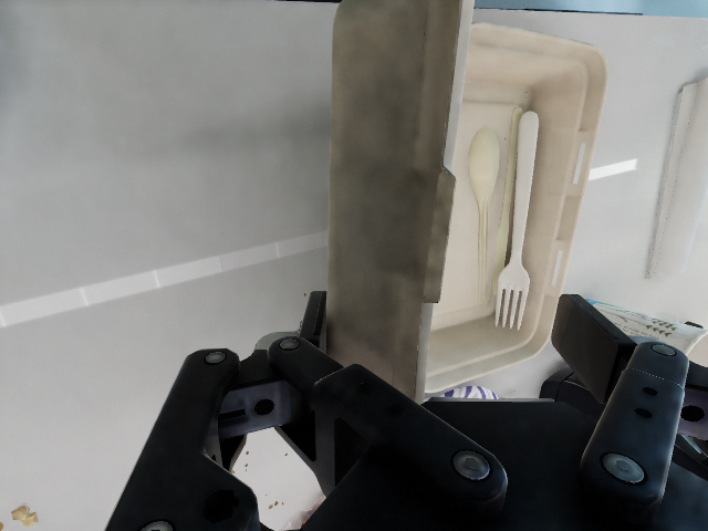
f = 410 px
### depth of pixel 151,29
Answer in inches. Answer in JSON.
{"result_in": 7.5}

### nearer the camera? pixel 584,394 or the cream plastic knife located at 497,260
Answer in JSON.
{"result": "cream plastic knife located at 497,260"}

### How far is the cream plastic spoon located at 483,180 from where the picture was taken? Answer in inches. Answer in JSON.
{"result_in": 12.3}

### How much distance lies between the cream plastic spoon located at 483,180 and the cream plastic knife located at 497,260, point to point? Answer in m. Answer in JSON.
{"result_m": 0.079}

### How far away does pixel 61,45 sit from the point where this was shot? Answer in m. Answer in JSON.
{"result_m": 0.176}

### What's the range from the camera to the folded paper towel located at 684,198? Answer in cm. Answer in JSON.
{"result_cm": 48.0}

